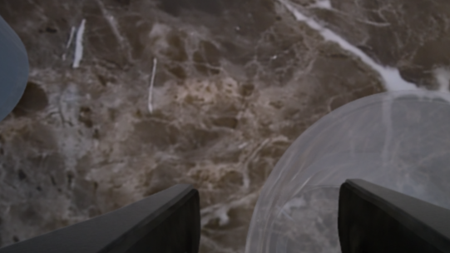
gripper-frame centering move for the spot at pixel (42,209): left: 9.6 cm / down: 4.1 cm
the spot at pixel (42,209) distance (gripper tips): 11.9 cm
